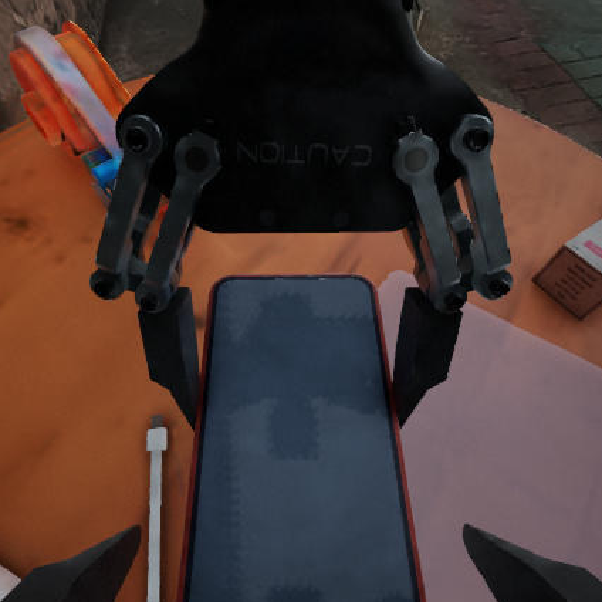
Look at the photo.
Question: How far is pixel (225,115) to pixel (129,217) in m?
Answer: About 0.034 metres

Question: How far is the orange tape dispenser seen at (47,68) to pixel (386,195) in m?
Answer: About 0.293 metres

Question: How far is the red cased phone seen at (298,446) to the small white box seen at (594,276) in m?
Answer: About 0.232 metres

